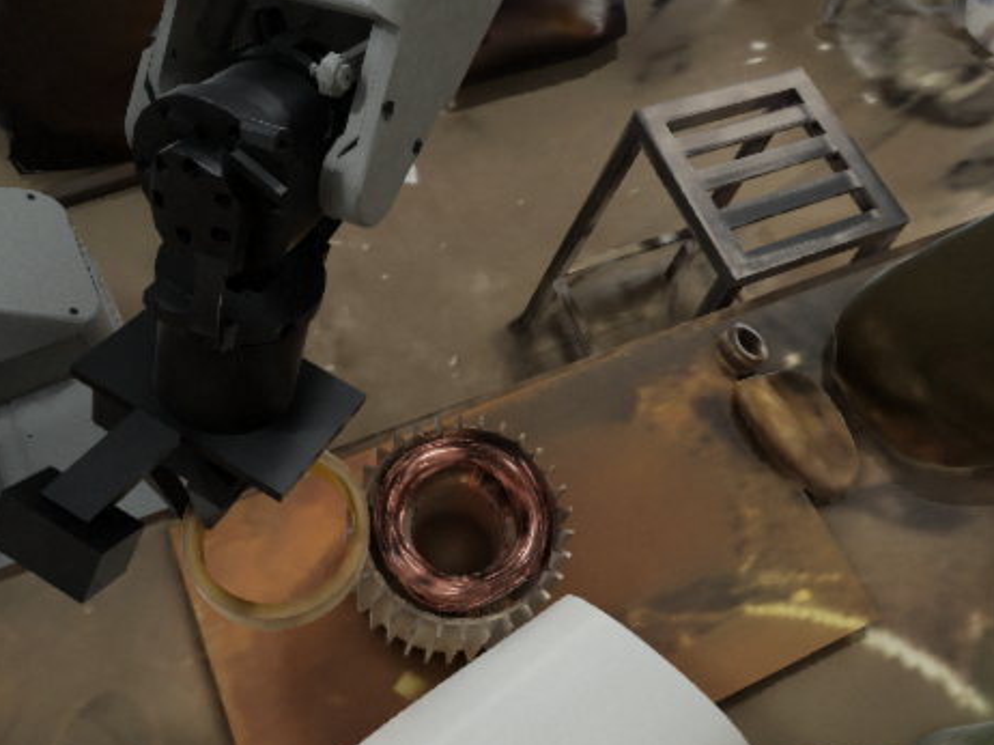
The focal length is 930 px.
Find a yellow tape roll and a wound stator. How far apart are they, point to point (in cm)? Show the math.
Yellow tape roll: at (229, 603), depth ≈ 41.9 cm
Wound stator: at (435, 489), depth ≈ 55.0 cm
Offset across the image ≈ 8.8 cm
Depth offset = 55.0 - 41.9 = 13.1 cm
Distance = √(offset across the image² + depth offset²) = √(8.8² + 13.1²) = 15.8 cm
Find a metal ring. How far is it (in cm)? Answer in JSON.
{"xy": [730, 345], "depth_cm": 68.7}
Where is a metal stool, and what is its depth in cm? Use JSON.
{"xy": [717, 242], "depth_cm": 104.7}
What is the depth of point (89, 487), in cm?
32.4
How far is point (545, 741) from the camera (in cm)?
44.5
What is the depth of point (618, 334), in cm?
165.8
